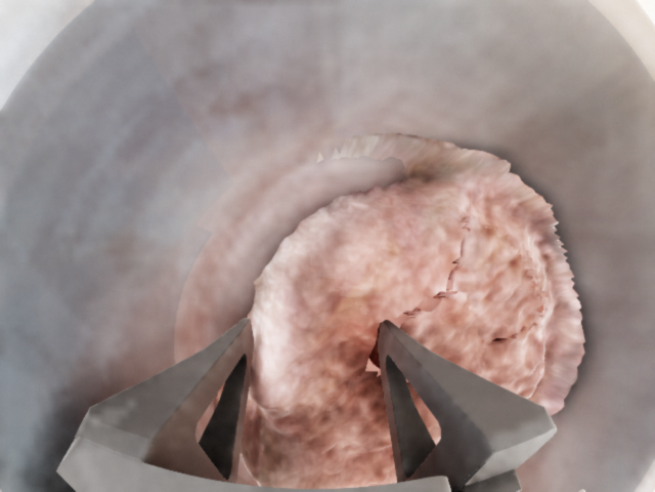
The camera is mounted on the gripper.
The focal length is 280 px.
What depth would a depth sensor at the camera report for the pinkish-brown food at (429, 173) in mm?
128 millimetres

Need depth of the surface at (586, 137) from the camera. (in mm)
64 millimetres

Given the surface at (216, 433) and the surface at (323, 152), return the one closer to the camera.
the surface at (216, 433)

Is the surface at (176, 202) farther from the camera than the surface at (524, 212)?
no

Is the surface at (546, 187) more distant from the camera than 50 millimetres?
yes

Where along the depth axis is the surface at (509, 371), counting from the camera in mm?
108 millimetres

